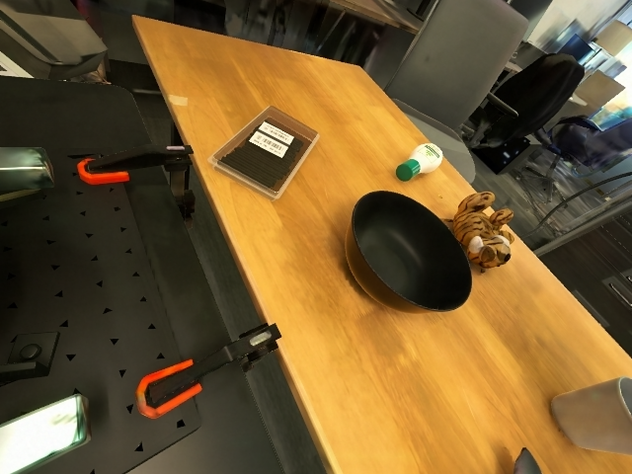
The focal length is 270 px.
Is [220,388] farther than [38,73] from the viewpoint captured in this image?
No

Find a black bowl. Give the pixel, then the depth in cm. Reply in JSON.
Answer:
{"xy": [411, 240], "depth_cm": 40.7}

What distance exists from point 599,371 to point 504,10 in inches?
57.69

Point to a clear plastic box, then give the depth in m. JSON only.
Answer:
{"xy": [261, 140], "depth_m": 0.398}

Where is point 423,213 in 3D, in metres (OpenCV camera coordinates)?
(0.154, -0.033, 0.390)

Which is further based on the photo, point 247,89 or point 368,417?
point 247,89

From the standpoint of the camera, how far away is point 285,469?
0.800 m

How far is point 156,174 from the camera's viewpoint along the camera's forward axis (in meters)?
0.324

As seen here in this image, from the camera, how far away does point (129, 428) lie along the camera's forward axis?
183mm

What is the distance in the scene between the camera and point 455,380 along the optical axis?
32.0cm

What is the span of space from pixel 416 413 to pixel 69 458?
0.923 ft

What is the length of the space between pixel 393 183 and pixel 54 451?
0.522 meters

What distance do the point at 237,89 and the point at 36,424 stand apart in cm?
50.9

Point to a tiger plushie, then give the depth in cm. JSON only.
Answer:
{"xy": [495, 247], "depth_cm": 43.1}

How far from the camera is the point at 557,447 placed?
322 millimetres

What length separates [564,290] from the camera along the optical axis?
1.779ft

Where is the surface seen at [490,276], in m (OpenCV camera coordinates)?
(0.304, 0.068, 0.472)

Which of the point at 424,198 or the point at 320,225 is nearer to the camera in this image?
the point at 320,225

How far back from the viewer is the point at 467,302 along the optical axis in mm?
408

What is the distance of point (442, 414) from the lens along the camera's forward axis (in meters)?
0.289

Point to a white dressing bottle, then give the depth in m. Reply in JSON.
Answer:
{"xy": [422, 160], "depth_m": 0.542}
